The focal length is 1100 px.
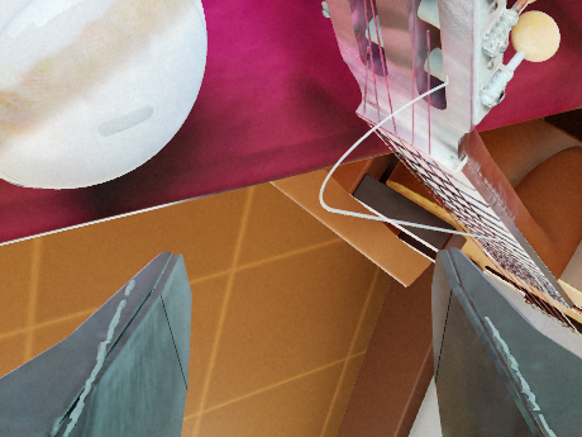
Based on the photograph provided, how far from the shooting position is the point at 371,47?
0.42 meters

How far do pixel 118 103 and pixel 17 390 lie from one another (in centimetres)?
26.6

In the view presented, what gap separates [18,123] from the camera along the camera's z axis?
0.35 metres

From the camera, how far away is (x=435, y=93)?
43.2cm

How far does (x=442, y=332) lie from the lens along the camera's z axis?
140mm

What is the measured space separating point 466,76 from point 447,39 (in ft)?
0.06

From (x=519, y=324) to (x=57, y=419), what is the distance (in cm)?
4.8

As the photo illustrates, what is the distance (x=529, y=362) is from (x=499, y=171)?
43.2cm

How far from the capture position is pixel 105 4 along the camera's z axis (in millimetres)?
349

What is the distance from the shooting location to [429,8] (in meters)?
0.39

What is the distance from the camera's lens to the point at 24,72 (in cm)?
34.6

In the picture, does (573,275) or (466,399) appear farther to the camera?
(573,275)

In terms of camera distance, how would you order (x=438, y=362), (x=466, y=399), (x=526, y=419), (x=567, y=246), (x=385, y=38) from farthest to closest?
(x=567, y=246) → (x=385, y=38) → (x=438, y=362) → (x=466, y=399) → (x=526, y=419)

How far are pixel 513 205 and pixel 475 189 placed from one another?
7.7 centimetres

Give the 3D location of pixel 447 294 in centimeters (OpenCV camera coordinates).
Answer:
(1.9, 0.9, 13.4)

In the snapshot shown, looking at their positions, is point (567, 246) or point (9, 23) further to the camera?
point (567, 246)

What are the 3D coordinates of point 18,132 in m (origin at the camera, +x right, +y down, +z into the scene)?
(-0.086, -0.027, 0.357)

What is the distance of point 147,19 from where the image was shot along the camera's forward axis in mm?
358

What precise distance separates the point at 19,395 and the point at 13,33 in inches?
10.31

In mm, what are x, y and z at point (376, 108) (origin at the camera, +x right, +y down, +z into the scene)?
(36, -47, 468)

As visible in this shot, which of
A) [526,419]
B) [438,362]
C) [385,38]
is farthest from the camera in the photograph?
[385,38]

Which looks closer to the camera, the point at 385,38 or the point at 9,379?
the point at 9,379

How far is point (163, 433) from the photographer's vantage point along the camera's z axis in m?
0.14
